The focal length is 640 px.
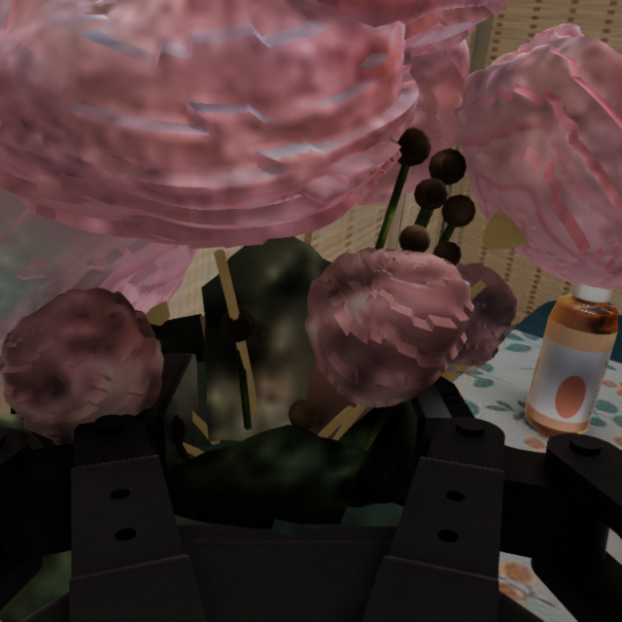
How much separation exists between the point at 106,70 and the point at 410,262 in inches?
2.22

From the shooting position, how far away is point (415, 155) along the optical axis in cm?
12.6

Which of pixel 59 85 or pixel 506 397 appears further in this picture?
pixel 506 397

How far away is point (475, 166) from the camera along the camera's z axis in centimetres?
13.1

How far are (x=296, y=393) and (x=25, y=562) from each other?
0.199ft

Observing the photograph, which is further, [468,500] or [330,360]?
[330,360]

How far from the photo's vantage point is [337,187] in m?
0.087

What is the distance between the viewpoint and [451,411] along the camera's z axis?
0.133 m

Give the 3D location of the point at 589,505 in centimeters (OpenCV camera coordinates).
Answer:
(4.3, 3.0, 9.8)

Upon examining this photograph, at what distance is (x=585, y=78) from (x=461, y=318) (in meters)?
0.045

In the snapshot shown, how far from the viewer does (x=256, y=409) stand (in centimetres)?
14.0

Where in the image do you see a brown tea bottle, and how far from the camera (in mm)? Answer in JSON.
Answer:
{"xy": [552, 406], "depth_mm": 680}

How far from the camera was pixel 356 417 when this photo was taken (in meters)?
0.151

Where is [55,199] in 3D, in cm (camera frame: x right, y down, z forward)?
(-3.5, -1.5, 8.8)

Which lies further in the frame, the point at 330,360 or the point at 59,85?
the point at 330,360

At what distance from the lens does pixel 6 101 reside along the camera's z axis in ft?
0.271

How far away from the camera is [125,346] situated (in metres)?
0.116

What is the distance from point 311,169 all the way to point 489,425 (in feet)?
0.196
